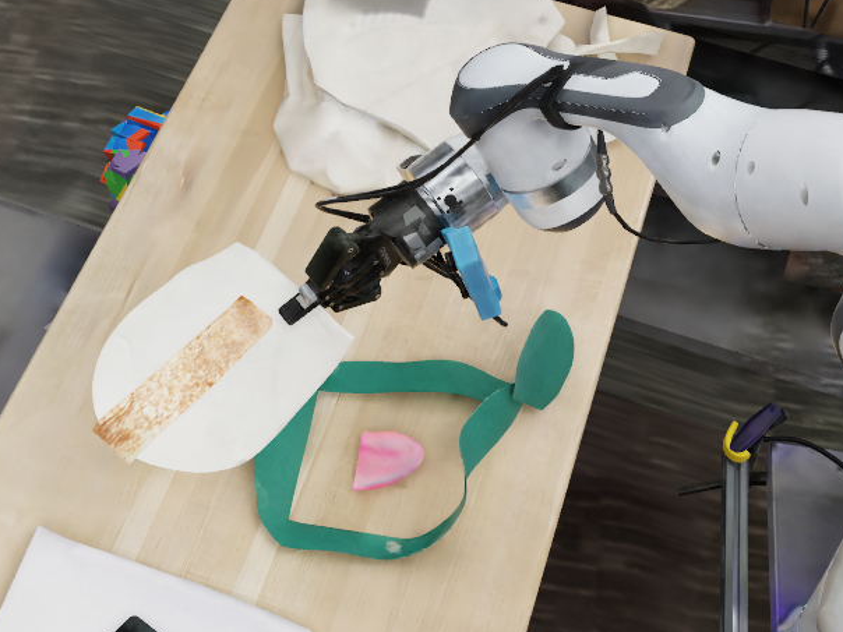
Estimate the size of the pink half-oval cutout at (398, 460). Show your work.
Real size ≈ 6.9 cm
Edges: (357, 460), (422, 460)
Apparent size = 422 - 357 = 65 px
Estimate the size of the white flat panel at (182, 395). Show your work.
Real size ≈ 23.4 cm
Edges: (123, 460), (290, 280)
Apparent size = √((290 - 123)² + (460 - 280)²) = 246 px
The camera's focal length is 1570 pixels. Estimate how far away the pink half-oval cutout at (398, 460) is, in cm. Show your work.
Distance from the camera = focal length · real size / apparent size = 1570 · 6.9 / 65 = 166.7 cm
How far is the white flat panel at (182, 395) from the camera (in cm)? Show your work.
Distance from the camera = focal length · real size / apparent size = 1570 · 23.4 / 246 = 149.3 cm
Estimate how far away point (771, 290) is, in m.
3.075
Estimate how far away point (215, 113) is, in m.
1.961
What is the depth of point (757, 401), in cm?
296.1
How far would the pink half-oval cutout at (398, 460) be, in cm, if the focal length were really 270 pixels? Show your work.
Distance from the camera = focal length · real size / apparent size = 270 · 6.9 / 65 = 28.7 cm
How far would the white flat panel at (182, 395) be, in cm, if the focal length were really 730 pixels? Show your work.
Distance from the camera = focal length · real size / apparent size = 730 · 23.4 / 246 = 69.4 cm
